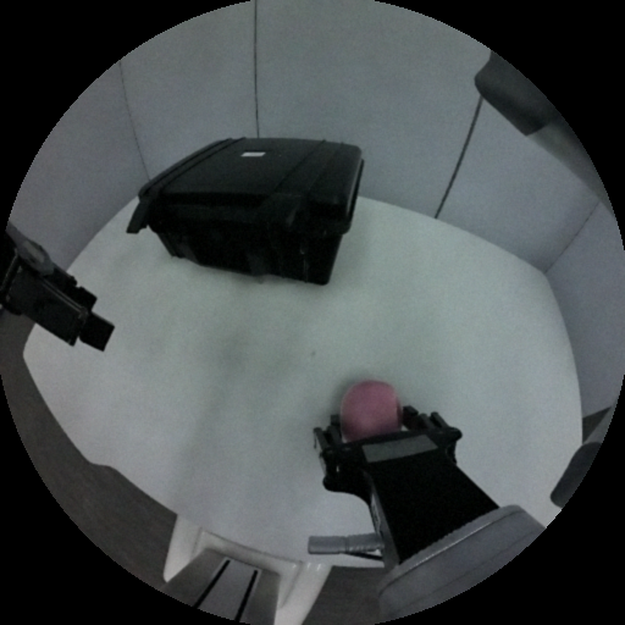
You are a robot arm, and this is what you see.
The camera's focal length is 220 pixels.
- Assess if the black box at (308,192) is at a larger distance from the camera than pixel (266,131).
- no
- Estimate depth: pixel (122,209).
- roughly 40.3 centimeters
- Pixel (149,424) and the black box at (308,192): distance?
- roughly 27.8 centimeters
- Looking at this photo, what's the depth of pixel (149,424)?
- roughly 16.8 centimeters
